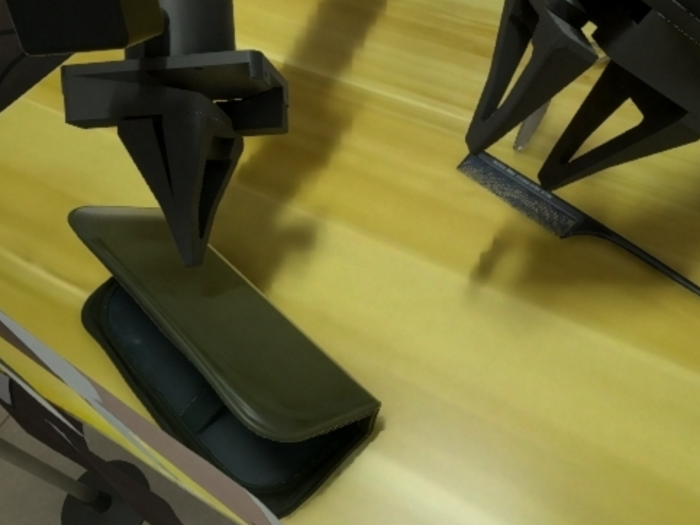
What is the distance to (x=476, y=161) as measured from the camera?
1.496ft

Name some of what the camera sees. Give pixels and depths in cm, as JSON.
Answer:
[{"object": "black tail comb", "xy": [486, 161], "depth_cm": 45.3}]

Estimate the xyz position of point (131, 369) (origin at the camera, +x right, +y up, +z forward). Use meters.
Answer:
(-0.136, -0.066, 0.374)

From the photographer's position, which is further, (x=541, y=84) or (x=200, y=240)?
(x=200, y=240)

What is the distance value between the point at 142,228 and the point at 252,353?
0.418 feet

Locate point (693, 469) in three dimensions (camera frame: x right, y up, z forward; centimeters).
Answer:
(18.4, -11.1, 31.4)

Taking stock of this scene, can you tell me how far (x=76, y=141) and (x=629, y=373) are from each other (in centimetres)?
47.1

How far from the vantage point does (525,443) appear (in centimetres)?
33.3

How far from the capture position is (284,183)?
0.47m

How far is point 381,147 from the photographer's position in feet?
1.58

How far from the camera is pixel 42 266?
44.8 cm

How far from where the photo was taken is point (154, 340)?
0.39 m

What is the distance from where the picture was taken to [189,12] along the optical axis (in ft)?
0.97

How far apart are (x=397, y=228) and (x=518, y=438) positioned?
168 mm

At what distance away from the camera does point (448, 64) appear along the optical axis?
1.740 feet

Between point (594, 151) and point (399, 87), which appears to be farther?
point (399, 87)

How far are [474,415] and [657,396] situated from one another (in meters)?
0.10

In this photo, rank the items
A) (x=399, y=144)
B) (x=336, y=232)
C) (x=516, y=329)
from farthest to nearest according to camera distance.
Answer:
(x=399, y=144) → (x=336, y=232) → (x=516, y=329)
